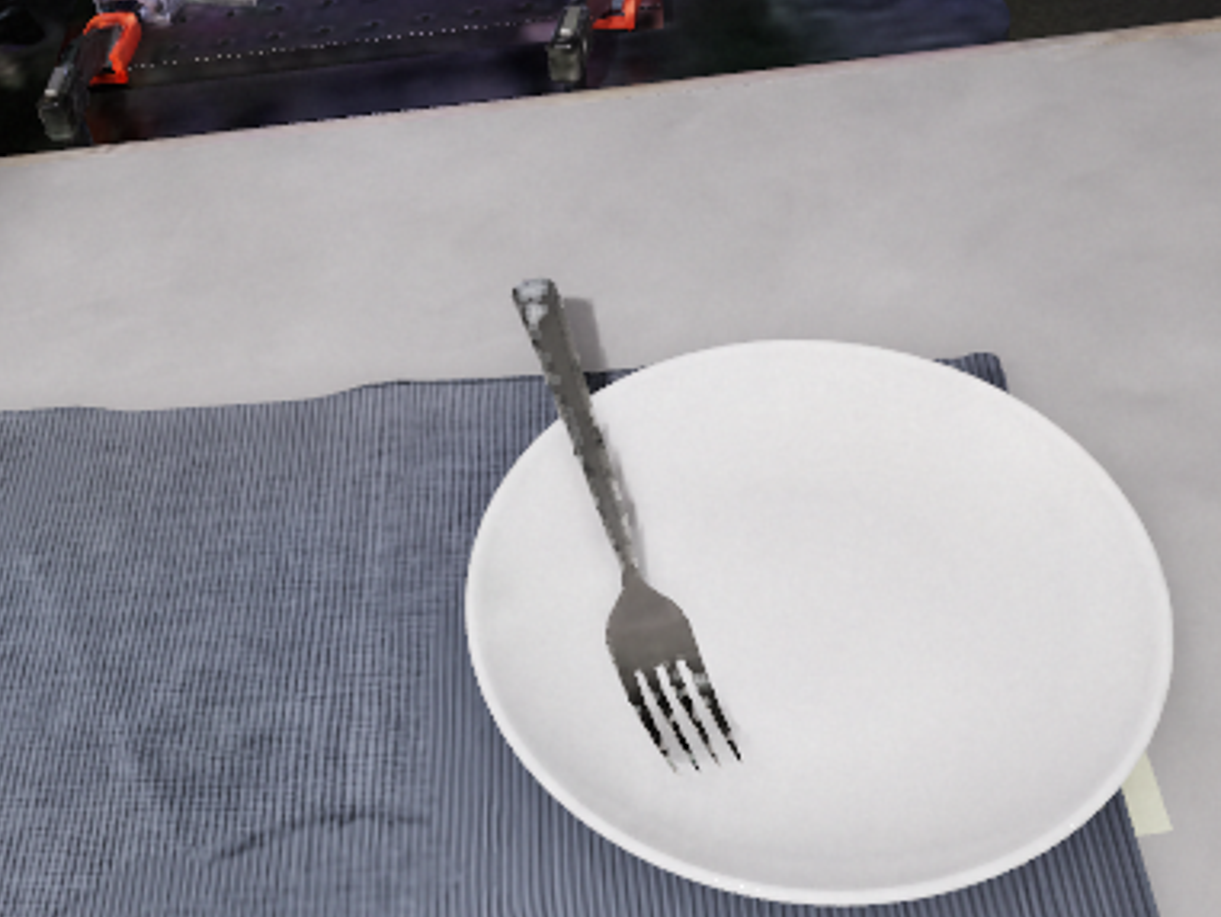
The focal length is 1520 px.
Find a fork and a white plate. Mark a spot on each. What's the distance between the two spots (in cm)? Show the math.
Fork: at (642, 623), depth: about 45.4 cm
White plate: at (969, 700), depth: about 42.5 cm
Difference across the image: about 8.9 cm
Depth difference = 45.4 - 42.5 = 2.9 cm
Straight-line distance = sqrt(difference across the image^2 + depth difference^2) = sqrt(8.9^2 + 2.9^2) = 9.4 cm
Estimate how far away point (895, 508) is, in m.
0.47
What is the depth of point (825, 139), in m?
0.62
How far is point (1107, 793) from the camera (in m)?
0.38
